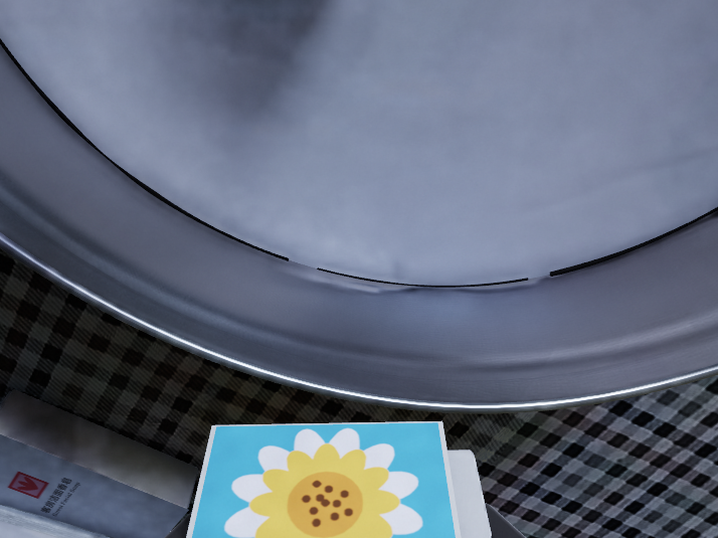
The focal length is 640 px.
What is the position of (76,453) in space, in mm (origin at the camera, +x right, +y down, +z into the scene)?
(-105, 69, 239)

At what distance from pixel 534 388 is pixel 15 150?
13.9 centimetres

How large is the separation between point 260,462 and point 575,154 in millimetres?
133

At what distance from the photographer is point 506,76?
0.173 m

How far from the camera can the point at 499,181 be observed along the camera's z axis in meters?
0.189

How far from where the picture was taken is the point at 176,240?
177 mm

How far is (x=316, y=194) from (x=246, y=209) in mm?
22

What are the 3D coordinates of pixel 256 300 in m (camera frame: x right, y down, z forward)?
(-0.028, 0.008, 0.174)

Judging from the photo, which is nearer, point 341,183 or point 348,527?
point 348,527

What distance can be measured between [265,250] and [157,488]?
11.5cm

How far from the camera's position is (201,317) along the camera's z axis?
0.511ft

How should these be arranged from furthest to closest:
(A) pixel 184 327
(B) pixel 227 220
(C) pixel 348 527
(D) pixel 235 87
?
(B) pixel 227 220 → (D) pixel 235 87 → (A) pixel 184 327 → (C) pixel 348 527

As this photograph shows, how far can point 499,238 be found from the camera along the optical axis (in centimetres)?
20.0

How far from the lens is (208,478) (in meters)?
0.097

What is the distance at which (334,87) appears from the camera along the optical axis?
17.4cm

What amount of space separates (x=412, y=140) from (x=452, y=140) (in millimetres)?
11

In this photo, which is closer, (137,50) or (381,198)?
(137,50)

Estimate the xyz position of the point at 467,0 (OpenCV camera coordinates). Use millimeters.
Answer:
(28, -69, 162)

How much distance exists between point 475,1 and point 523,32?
1.6 cm

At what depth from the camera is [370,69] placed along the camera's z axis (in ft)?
0.561

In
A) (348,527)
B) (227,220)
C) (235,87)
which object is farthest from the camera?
(227,220)

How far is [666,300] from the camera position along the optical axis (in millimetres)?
179
